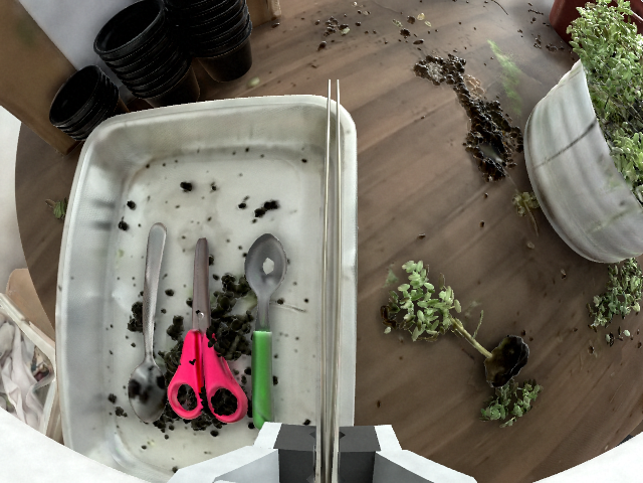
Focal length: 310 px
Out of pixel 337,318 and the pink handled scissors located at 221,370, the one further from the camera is the pink handled scissors located at 221,370.
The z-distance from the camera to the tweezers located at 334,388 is 0.073 metres.
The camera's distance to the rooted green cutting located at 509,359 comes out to 0.174 metres.
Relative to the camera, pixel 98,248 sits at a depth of 0.206 metres.
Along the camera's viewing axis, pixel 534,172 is 0.202 metres out.
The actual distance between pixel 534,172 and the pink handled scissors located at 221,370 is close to 0.279 metres.
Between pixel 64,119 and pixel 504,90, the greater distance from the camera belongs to pixel 504,90.
